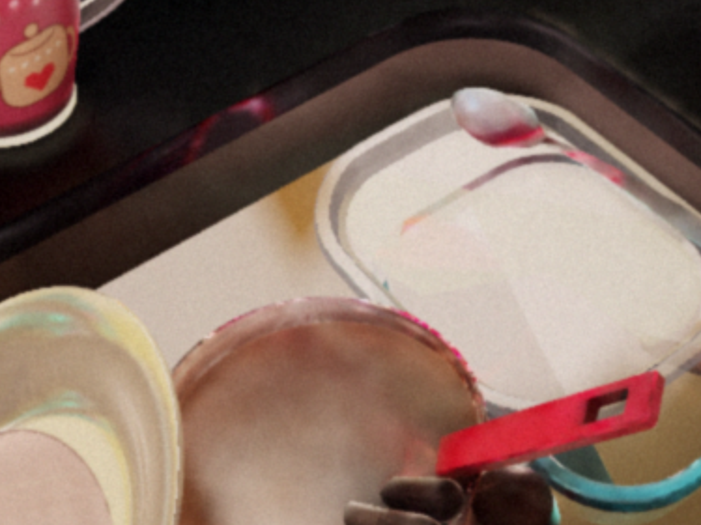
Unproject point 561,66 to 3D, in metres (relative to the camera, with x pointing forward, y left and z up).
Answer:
(0.682, -0.102, 0.095)

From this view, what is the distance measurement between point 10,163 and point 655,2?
312mm

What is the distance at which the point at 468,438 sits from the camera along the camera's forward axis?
0.53 m

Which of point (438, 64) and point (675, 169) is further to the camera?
point (438, 64)

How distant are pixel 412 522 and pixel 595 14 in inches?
11.56

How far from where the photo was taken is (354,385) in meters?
0.57

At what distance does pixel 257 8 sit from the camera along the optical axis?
27.38 inches

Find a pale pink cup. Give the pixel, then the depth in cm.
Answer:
[30,509], 54.3 cm

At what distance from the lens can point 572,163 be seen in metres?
0.68

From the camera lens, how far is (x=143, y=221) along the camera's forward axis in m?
0.66

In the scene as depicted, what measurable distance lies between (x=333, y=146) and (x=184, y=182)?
0.09 metres

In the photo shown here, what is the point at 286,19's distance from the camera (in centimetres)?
68.8

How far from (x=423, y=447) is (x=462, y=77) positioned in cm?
23.8

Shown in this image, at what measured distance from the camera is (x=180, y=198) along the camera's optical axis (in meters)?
0.66

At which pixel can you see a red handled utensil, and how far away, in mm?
(576, 423), 491 mm

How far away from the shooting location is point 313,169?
70.4cm

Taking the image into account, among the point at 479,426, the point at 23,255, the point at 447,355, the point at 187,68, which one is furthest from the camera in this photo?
the point at 187,68

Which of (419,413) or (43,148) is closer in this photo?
(419,413)

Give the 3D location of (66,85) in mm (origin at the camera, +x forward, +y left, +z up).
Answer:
(635, 128, 80)
